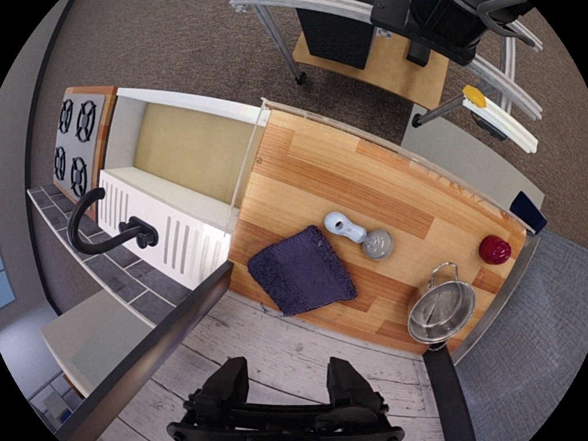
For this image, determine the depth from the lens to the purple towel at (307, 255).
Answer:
250 mm
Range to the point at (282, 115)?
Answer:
229 mm
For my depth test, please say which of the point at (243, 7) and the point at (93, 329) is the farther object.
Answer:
the point at (93, 329)
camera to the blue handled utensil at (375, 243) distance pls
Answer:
224 mm
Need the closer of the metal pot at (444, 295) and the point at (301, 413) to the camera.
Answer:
the point at (301, 413)
